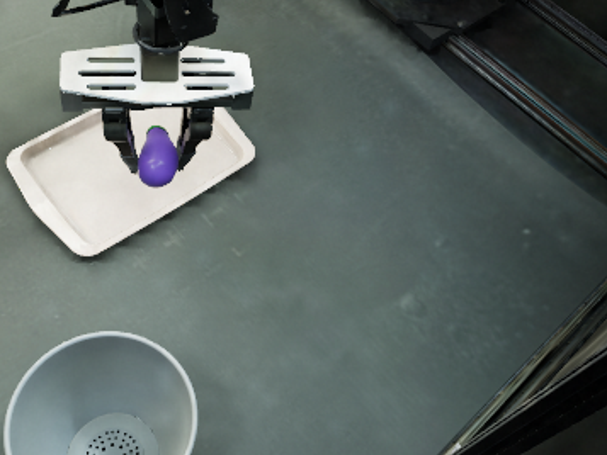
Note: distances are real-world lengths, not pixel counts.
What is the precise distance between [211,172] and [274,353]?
20.5cm

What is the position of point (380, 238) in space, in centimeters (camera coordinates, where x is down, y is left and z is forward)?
(1.1, -7.8, 70.0)

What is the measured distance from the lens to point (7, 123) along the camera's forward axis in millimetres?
694

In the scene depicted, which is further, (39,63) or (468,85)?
(468,85)

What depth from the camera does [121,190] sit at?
0.672 meters

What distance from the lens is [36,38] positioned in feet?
2.496

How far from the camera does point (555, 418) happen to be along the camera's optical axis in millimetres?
388

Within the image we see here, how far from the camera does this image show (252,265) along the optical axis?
0.658 m

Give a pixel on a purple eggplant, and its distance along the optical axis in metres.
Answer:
[158,158], 0.585 metres

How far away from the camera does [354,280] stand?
0.669 m

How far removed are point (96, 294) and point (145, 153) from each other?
0.137 metres

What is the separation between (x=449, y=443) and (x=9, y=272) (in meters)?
0.420

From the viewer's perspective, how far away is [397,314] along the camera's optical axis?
65.8 centimetres

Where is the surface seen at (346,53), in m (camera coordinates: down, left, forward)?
(-0.216, -0.053, 0.834)

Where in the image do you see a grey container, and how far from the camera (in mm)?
(80, 379), 521 mm

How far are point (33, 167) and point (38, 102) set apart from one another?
0.285ft

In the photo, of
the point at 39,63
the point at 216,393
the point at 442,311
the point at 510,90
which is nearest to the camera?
the point at 216,393

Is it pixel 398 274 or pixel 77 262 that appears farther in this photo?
pixel 398 274

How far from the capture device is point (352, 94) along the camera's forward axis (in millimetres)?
799
